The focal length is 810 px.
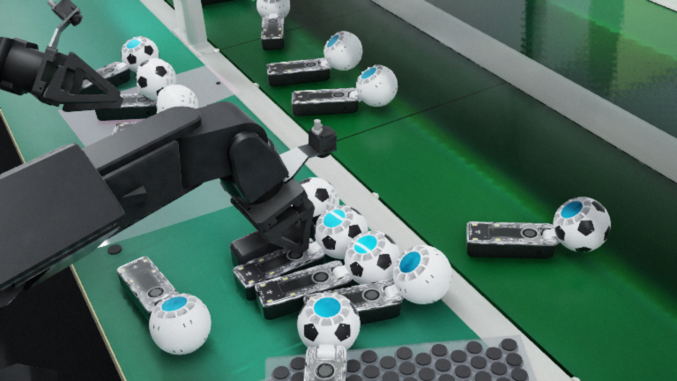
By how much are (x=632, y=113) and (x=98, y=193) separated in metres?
0.873

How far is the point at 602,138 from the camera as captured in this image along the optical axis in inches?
47.30

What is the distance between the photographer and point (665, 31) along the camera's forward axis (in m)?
1.487

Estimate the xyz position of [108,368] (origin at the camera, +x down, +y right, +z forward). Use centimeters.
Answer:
(41.7, -53.9, 191.0)

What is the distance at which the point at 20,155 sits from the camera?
4.130 ft

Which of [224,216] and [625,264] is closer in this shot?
[625,264]

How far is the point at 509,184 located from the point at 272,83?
0.470m

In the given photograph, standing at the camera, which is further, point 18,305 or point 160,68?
point 18,305

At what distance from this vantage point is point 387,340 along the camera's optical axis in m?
0.892

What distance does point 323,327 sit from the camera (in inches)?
32.45

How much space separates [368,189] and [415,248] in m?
0.245

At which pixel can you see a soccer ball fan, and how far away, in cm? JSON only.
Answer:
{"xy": [590, 229], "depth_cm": 94.1}

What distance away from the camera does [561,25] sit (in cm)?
153.3

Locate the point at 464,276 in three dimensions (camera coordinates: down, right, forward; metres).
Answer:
(0.103, 0.152, 0.975)

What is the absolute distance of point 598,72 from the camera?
137.2 centimetres

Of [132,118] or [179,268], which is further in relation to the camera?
[132,118]

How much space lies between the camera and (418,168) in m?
1.168

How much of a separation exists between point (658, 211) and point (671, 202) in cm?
2.9
